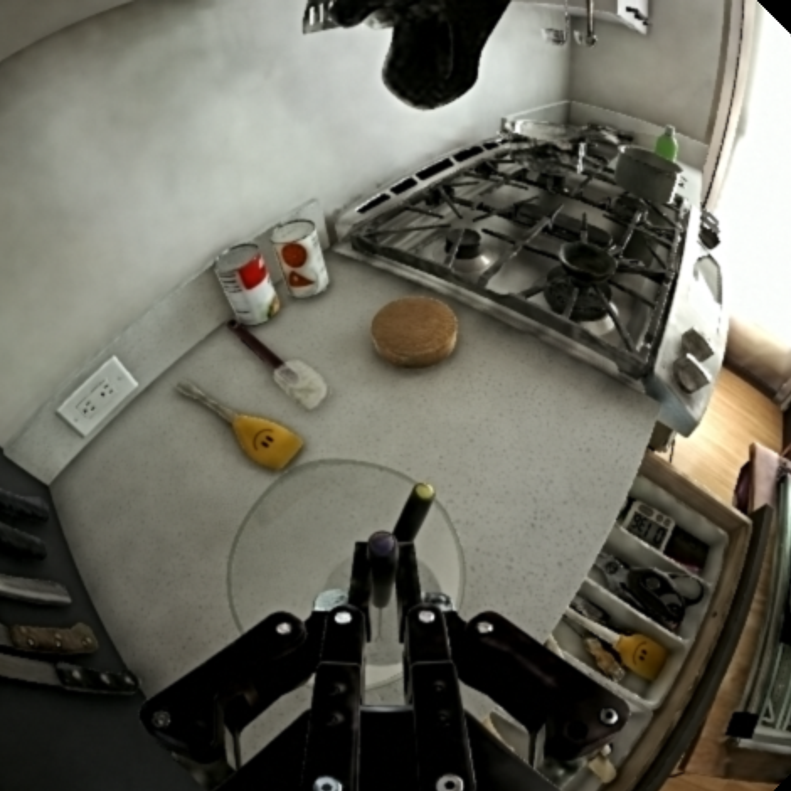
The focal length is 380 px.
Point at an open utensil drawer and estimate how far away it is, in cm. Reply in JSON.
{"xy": [721, 650], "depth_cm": 25.5}
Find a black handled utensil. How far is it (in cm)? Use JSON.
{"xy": [381, 568], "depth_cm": 13.4}
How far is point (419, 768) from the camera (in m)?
0.056
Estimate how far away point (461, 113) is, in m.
0.776
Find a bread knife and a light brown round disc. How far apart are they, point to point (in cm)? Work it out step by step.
Bread knife: pixel (91, 680), depth ≈ 21.0 cm
Light brown round disc: pixel (424, 340), depth ≈ 47.3 cm
Gap across the image ≈ 45.4 cm
Depth gap = 47.3 − 21.0 = 26.3 cm
Straight-line distance = √(gap across the image² + depth gap²) = √(45.4² + 26.3²) = 52.5 cm
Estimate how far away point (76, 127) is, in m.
0.275
